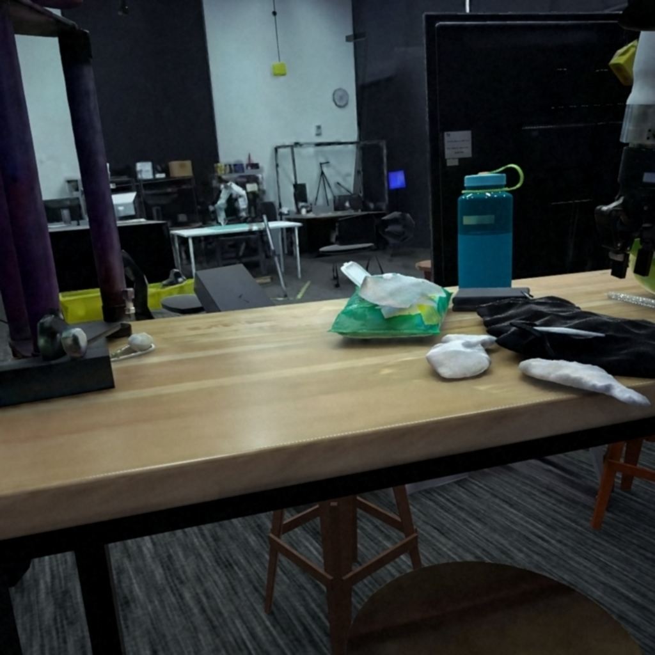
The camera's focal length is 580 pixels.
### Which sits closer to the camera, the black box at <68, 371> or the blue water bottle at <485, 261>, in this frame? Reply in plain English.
It looks like the black box is nearer.

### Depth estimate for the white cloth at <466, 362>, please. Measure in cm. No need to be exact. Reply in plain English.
The white cloth at <466, 362> sits about 62 cm away.

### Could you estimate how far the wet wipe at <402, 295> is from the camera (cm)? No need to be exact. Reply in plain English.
Estimated at 76 cm.

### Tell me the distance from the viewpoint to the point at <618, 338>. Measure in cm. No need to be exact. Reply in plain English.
65 cm or so.

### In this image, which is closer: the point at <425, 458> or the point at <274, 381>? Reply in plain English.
The point at <425, 458> is closer.

